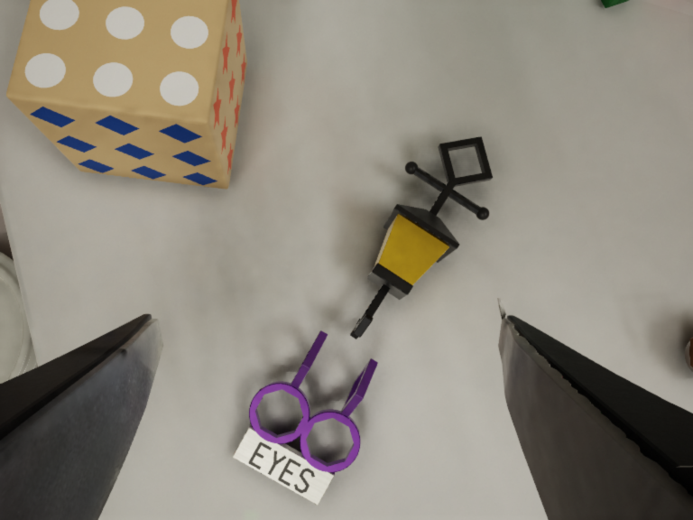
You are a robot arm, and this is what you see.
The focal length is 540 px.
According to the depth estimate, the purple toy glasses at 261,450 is 7.3 in from the camera.
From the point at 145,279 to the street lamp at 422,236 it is 4.0 in.
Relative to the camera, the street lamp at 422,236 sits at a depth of 7.4 in.
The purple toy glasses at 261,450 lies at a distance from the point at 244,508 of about 0.8 in.
